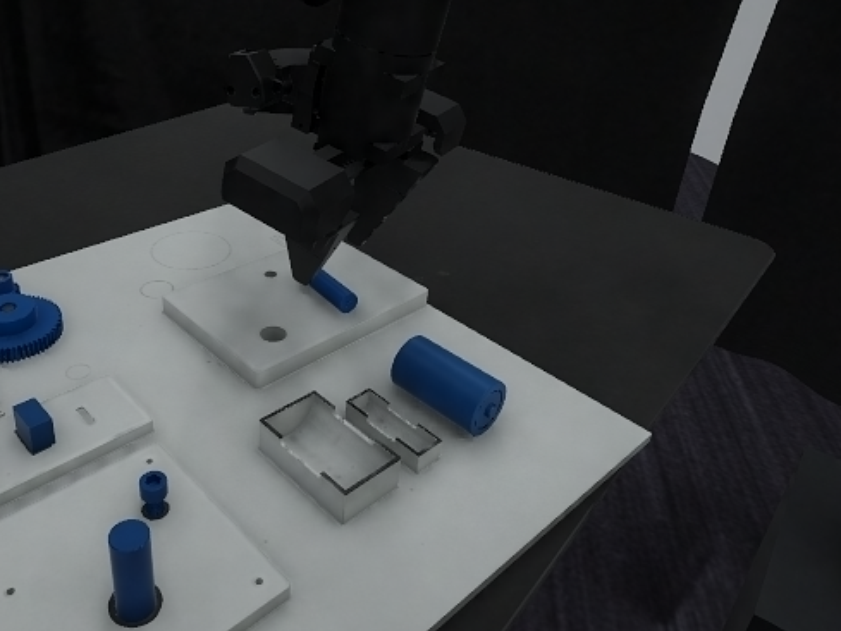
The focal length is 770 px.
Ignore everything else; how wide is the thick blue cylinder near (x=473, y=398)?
Around 1.3 in.

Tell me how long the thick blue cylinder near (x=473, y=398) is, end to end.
Around 2.5 in.

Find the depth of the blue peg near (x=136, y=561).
Around 11.6 in.

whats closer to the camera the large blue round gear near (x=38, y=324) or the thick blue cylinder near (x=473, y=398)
The thick blue cylinder.

